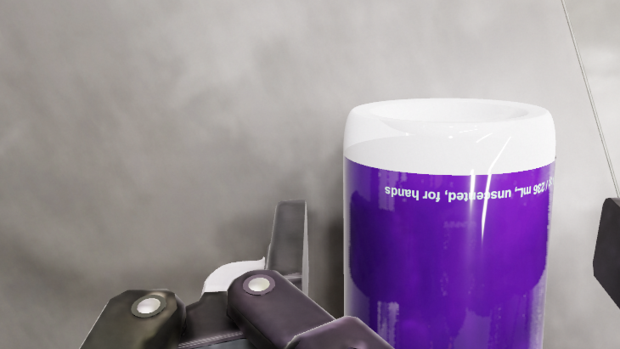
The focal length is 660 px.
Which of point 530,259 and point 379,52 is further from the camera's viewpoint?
point 379,52

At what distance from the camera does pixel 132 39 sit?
17.0 cm

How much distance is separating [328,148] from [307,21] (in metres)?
0.033

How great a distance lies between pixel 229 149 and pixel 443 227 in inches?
2.68

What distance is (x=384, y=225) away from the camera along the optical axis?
5.41 inches

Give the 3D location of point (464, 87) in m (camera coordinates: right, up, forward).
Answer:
(0.040, 0.022, 0.172)

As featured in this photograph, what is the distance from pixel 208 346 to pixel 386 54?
0.092m

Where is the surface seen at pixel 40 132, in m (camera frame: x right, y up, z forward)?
(-0.072, 0.011, 0.176)

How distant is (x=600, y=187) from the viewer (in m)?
0.178

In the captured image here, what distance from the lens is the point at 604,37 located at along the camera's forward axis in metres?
1.012

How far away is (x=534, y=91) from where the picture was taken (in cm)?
17.2

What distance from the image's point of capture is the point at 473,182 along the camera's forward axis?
129 millimetres

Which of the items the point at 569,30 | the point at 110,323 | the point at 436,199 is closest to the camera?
the point at 110,323

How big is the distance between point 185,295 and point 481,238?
9.1 cm

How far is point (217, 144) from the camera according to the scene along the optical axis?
17.6 cm

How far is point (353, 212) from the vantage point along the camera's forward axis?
14.6 cm

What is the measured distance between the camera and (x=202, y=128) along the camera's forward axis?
175 mm

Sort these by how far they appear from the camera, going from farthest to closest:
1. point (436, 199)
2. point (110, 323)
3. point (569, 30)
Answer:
point (569, 30) → point (436, 199) → point (110, 323)

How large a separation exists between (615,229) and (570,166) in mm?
29

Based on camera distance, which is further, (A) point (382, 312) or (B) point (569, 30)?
(B) point (569, 30)

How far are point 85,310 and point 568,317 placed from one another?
0.450 feet

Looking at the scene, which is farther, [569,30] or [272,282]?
[569,30]

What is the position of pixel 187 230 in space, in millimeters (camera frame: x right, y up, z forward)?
(-34, -15, 182)
